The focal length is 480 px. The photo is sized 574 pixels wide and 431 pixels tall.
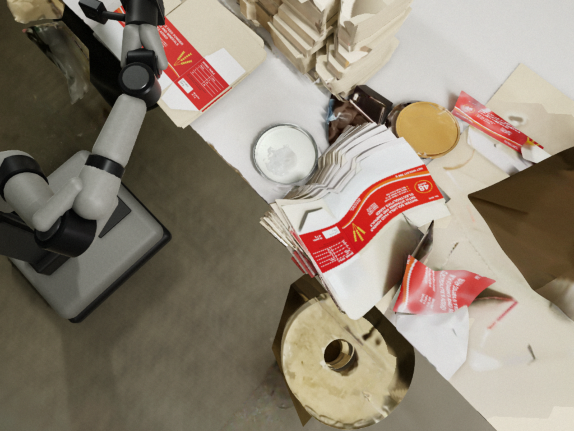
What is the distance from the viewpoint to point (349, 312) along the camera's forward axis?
3.182 feet

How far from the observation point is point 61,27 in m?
1.422

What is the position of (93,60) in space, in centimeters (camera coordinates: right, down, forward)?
(-67.2, -53.6, 166.0)

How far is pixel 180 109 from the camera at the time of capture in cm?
109.7

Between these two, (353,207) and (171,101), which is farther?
(171,101)

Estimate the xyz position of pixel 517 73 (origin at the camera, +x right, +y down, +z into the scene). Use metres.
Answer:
(0.553, -0.342, 1.151)

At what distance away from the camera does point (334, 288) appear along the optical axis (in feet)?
3.191

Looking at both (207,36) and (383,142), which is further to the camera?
(207,36)

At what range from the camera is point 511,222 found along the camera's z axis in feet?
3.171

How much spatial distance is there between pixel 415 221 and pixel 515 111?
0.382 m

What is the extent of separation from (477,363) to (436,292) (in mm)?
167

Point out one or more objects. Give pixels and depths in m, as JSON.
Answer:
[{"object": "flattened carton", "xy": [497, 138], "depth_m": 1.091}, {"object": "opened carton", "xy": [431, 339], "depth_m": 0.994}, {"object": "round shallow container", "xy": [286, 163], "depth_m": 1.086}]

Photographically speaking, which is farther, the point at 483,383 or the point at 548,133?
the point at 548,133

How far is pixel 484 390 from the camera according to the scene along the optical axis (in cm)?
97.9

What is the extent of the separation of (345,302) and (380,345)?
0.408 m

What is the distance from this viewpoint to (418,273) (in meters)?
1.000

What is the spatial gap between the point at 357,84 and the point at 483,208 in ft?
1.307

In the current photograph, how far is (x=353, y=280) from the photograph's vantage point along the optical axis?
98.8 cm
